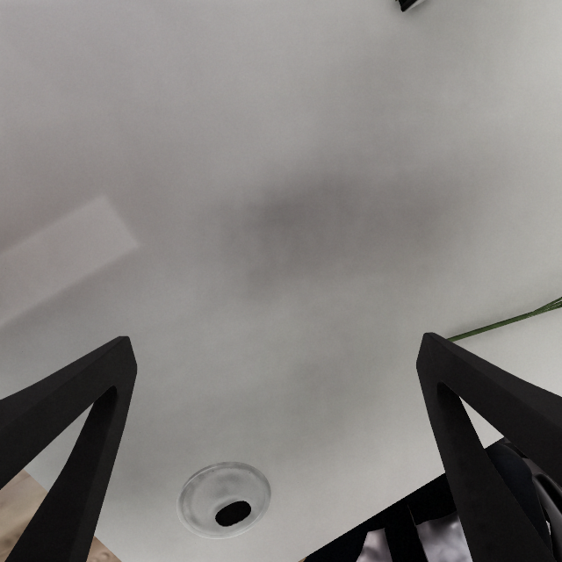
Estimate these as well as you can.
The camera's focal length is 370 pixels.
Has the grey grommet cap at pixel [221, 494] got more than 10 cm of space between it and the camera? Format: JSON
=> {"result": true}
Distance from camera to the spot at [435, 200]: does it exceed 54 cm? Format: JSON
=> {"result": false}
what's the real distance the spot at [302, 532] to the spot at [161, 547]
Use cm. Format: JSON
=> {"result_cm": 10.9}
